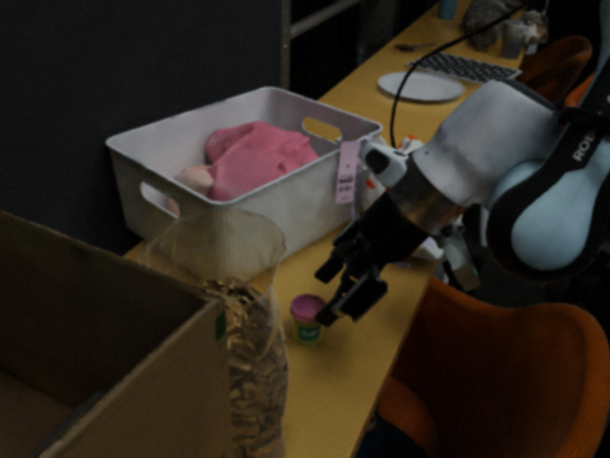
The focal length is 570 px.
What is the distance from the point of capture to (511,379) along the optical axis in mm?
892

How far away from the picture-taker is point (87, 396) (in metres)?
0.622

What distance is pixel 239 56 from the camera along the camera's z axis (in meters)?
1.197

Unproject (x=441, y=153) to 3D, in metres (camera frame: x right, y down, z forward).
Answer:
(0.143, -0.079, 0.605)

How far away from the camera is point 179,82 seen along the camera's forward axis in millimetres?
1047

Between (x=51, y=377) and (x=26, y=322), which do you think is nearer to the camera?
(x=26, y=322)

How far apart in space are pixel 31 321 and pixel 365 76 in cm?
134.4

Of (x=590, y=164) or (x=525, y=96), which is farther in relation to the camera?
(x=525, y=96)

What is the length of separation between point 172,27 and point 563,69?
1.310 meters

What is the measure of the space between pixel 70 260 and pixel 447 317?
0.718 metres

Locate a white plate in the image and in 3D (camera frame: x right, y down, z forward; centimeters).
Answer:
(432,83), at (37.4, -42.7, 168.9)

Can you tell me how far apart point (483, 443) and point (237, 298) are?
1.714 ft

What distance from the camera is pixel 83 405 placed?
21.41 inches

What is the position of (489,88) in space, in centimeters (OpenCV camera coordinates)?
(18.7, -14.2, 58.2)

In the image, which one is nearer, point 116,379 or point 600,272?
point 116,379

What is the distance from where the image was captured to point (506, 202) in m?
0.526

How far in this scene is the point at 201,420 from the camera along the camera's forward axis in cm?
46.2

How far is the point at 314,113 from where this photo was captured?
1.085 metres
